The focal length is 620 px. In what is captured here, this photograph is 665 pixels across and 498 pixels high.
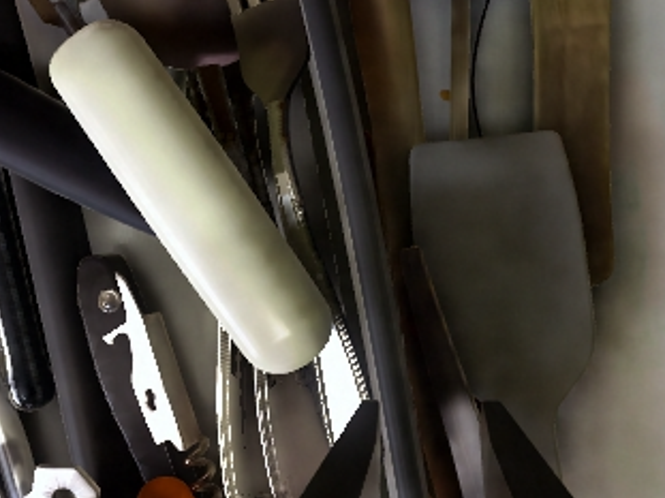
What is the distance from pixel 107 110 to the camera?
175 millimetres

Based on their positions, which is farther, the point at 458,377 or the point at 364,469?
the point at 458,377

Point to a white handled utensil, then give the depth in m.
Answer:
(144, 161), 0.175 m

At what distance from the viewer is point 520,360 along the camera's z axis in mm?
189

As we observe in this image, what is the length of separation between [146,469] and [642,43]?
0.217 meters

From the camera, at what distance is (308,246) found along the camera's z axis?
0.611 ft

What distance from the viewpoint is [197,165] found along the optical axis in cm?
17.3

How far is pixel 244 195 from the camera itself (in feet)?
0.577

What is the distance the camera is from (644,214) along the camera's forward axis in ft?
0.641

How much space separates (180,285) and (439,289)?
0.089 m

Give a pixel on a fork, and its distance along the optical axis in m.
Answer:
[338,379], 0.197 m

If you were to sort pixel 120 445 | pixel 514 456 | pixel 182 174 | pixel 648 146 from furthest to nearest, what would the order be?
1. pixel 120 445
2. pixel 648 146
3. pixel 182 174
4. pixel 514 456

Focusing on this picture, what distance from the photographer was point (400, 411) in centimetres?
16.5

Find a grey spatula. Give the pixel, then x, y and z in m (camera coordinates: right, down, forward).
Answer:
(527, 255), at (0.062, 0.002, 0.189)

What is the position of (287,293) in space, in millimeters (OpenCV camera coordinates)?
(-12, 12, 173)

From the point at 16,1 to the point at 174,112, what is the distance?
8.1 cm

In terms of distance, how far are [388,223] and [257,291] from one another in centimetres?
5.5

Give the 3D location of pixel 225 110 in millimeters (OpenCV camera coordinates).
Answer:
(-31, -41, 189)

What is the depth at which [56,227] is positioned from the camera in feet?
0.715

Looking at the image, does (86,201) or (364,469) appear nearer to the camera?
(364,469)
